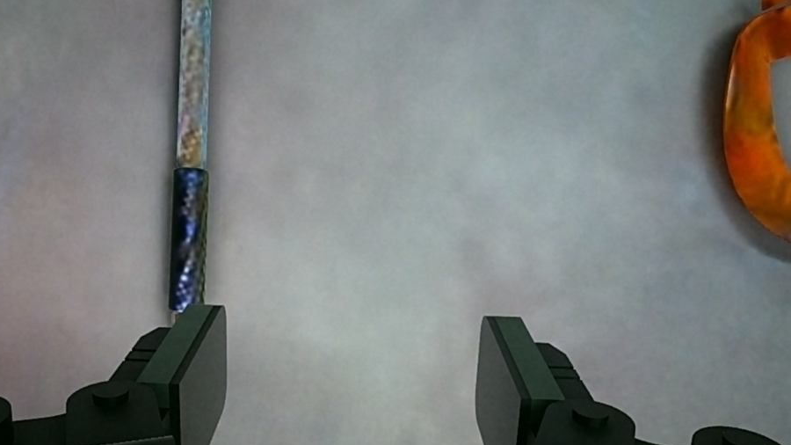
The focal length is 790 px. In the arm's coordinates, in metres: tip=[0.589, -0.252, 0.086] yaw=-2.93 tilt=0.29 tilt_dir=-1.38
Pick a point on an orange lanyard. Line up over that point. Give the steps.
Orange lanyard: pixel (747, 157)
Where the gripper would land: (352, 321)
Gap right in the image ≈ 0.113 m
Gap up in the image ≈ 0.054 m
Image right, in the arm's axes = (cos(yaw), sin(yaw)) = (cos(-2.93), sin(-2.93)) = (-0.978, -0.210)
Image up, in the arm's axes = (-sin(yaw), cos(yaw)) = (0.210, -0.978)
Move = gap right * image right + gap up * image up = 0.113 * (-0.978, -0.210) + 0.054 * (0.210, -0.978) = (-0.099, -0.077) m
Goal = tip + move = (0.589, -0.252) + (-0.099, -0.077) = (0.490, -0.329) m
Distance to move = sqrt((-0.099)^2 + (-0.077)^2) = 0.125 m
Already lined up (within 0.02 m)? 0.125 >= 0.02, so no
